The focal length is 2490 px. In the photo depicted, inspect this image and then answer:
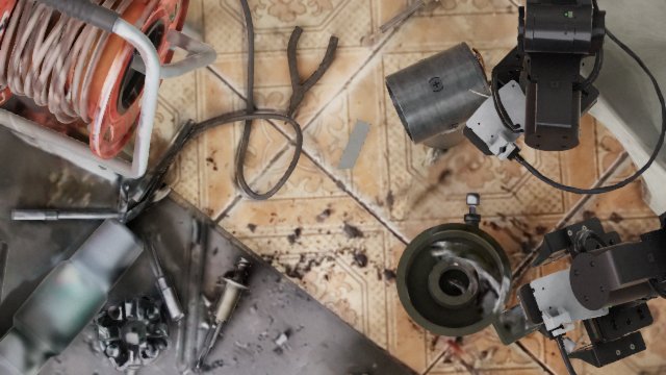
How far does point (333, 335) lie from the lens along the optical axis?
2.90 metres

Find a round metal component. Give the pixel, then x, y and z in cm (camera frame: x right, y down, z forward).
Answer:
[161, 341], at (-19.9, 17.9, 290.4)

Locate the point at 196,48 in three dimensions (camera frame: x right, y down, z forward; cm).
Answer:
(-15.8, -16.1, 288.3)

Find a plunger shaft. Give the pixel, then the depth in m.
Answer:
[232,299], 2.891 m

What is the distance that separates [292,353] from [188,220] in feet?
0.66

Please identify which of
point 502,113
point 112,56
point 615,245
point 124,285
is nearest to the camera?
point 615,245

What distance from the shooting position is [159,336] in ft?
9.53

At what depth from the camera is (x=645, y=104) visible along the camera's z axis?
2.78 meters

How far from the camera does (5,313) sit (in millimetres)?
2925

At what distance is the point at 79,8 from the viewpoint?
267.2 cm

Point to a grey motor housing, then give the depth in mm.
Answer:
[426,94], 2784 mm

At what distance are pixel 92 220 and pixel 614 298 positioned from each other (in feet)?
2.61

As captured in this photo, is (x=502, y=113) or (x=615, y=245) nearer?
(x=615, y=245)

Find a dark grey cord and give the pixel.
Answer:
(242,150)

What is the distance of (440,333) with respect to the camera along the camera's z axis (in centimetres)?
281.4

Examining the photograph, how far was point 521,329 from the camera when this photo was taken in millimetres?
2811

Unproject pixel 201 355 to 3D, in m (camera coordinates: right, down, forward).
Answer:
(-0.153, 0.195, 2.899)

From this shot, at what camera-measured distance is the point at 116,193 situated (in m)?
2.95

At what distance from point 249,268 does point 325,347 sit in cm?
13.0

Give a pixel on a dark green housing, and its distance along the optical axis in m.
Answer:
[456,260], 2.841 m

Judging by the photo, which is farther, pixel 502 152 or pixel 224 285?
pixel 224 285

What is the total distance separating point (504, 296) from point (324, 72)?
359 millimetres
